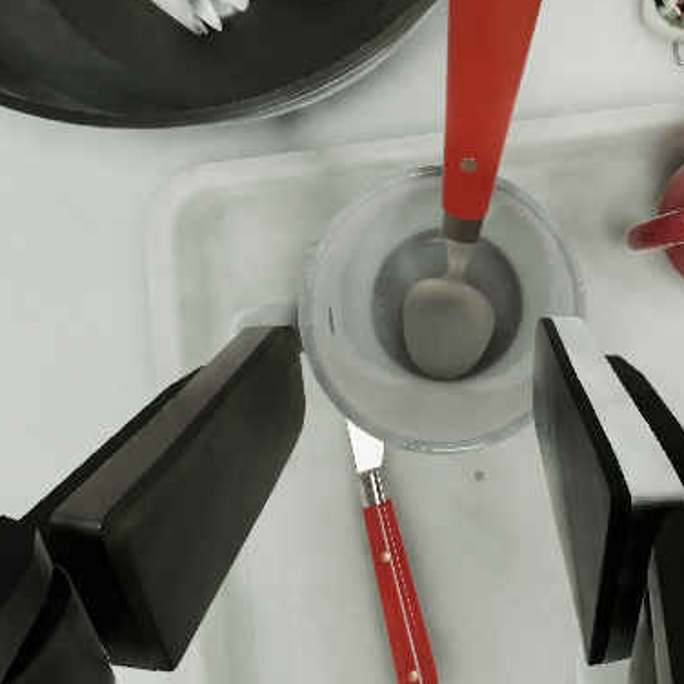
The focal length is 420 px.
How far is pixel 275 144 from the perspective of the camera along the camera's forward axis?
0.750ft

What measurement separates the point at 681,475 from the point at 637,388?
0.048 ft

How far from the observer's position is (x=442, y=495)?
219 mm

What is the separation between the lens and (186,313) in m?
0.223

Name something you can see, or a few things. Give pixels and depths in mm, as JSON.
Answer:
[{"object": "red handled knife", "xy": [397, 610], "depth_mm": 220}]

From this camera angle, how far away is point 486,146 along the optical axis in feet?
0.278

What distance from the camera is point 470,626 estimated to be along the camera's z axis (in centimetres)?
22.3

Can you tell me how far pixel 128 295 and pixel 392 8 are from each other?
0.677 feet

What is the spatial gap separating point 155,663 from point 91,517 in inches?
0.77

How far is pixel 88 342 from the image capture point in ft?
0.871

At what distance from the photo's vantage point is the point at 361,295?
0.614ft

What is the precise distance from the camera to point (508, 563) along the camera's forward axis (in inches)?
8.45

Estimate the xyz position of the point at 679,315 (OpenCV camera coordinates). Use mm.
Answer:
(173, -14, 176)

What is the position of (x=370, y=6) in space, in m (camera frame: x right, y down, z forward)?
(0.017, -0.188, 0.201)
